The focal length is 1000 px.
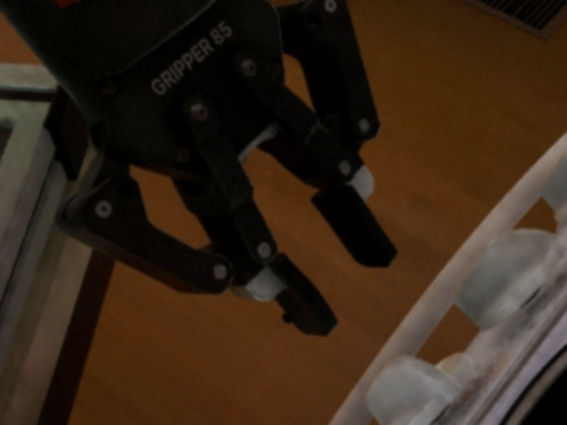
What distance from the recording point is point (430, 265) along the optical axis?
4.836 feet

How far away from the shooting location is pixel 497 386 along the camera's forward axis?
0.369 meters

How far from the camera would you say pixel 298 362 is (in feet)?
4.577

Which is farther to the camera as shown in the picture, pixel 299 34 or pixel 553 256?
pixel 553 256

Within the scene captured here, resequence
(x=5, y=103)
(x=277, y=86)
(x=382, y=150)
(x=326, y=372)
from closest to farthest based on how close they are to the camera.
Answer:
(x=277, y=86)
(x=5, y=103)
(x=326, y=372)
(x=382, y=150)

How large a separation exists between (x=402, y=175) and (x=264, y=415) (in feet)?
1.498

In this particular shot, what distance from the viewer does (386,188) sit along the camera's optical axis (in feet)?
5.140

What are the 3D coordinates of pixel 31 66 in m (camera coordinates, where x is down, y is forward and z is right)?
(-0.065, 0.460, -0.113)

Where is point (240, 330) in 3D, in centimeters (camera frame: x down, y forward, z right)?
(16.8, 143.4, -6.1)

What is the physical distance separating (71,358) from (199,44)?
0.204 metres

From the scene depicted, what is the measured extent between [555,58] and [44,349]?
4.712ft

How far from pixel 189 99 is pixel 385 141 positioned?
1.298 meters

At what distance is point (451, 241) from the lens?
4.910ft

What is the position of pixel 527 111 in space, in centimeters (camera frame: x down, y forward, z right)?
(-16.8, 164.2, 40.4)

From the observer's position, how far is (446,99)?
1.671m

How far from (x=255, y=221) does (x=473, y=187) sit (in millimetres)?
1235

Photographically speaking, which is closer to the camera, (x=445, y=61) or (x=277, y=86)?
(x=277, y=86)

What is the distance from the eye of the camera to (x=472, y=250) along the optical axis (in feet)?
1.833

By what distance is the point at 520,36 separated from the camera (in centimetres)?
174.8

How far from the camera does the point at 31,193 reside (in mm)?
426

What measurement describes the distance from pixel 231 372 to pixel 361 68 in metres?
1.050

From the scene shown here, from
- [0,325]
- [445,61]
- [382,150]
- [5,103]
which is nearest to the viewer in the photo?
[0,325]

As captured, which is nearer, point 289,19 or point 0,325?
point 289,19
